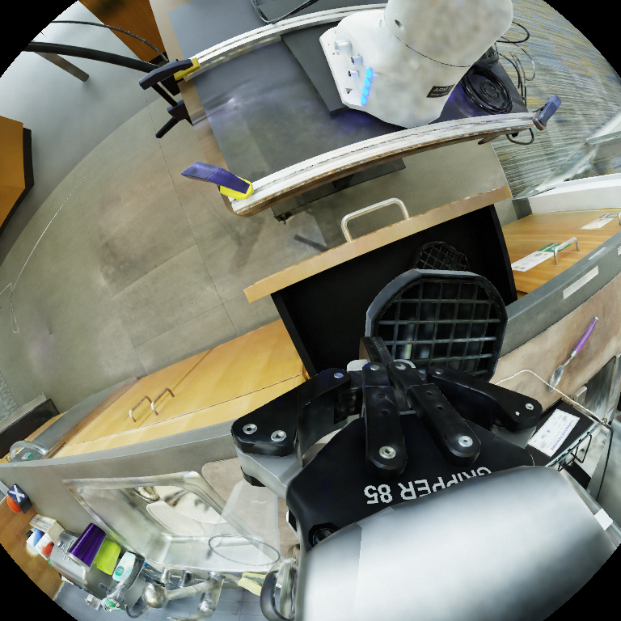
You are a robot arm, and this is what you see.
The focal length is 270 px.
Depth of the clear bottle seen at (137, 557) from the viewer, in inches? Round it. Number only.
17
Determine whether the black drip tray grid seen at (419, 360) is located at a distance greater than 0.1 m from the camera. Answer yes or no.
Yes
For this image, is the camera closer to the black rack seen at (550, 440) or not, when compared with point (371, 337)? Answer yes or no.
No
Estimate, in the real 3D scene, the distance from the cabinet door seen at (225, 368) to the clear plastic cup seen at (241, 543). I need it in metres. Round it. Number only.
0.49
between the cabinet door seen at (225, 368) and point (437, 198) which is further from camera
point (437, 198)
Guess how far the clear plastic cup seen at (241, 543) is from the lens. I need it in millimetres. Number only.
273
